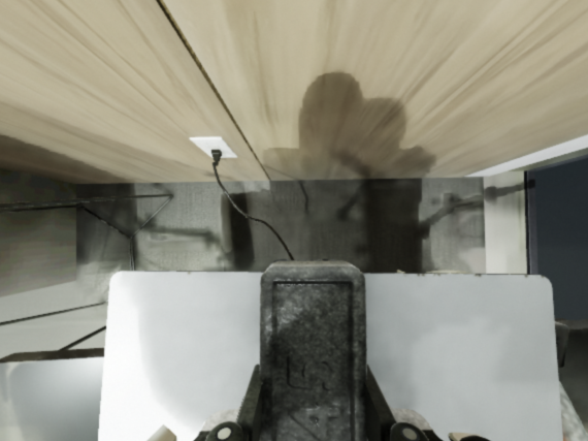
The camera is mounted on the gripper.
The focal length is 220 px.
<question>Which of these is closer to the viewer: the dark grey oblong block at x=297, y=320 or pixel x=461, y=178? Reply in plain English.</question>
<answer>Pretty sure it's the dark grey oblong block at x=297, y=320.</answer>
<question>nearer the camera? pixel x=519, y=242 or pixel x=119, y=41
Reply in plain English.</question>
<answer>Pixel x=119, y=41 is closer to the camera.</answer>
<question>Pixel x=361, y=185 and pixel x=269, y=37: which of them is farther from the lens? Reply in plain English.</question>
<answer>Probably pixel x=361, y=185.</answer>
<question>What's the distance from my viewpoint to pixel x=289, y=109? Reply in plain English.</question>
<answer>Around 467 mm.</answer>
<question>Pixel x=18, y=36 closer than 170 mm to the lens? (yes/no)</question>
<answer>no</answer>
